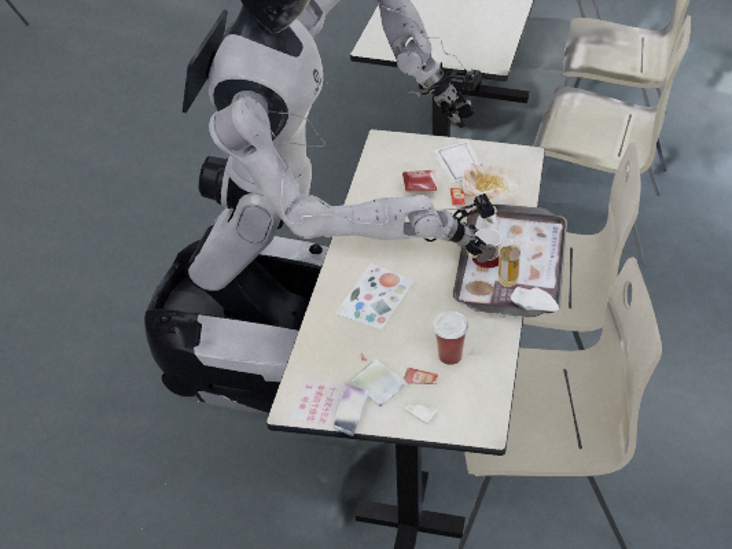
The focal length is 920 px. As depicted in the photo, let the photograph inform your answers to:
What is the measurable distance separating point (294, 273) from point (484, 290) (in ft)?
2.99

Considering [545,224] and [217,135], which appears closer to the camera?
[217,135]

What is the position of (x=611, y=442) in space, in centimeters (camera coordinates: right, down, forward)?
(68.4, 46.8, 254.5)

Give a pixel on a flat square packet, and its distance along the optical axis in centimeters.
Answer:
(375, 374), 235.0 centimeters

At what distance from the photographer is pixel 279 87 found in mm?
2353

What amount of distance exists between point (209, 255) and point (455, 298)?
0.86 m

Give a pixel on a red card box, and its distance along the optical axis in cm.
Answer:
(415, 177), 285.0 cm

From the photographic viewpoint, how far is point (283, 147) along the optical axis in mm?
2546

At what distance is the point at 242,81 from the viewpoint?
2.33 metres

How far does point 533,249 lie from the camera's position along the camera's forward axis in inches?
104.04

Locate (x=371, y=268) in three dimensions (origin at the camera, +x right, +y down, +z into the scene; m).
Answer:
(0.016, -0.018, 2.632)

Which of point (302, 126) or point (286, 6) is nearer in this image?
point (286, 6)

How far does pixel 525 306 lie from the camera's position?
8.043 ft

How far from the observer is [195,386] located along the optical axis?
3.09 meters

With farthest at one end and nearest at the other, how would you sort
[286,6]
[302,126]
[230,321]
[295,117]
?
[230,321] → [302,126] → [295,117] → [286,6]

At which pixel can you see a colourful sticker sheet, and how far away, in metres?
(381, 291), 2.565 metres

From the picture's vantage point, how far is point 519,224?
2.72 meters

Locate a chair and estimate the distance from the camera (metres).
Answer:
(580, 117), 3.589 metres

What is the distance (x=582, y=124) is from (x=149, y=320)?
1.80 m

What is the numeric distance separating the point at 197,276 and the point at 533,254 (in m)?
1.11

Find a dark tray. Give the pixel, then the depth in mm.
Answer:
(537, 216), 2727 mm

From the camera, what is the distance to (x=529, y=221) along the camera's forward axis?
8.950ft
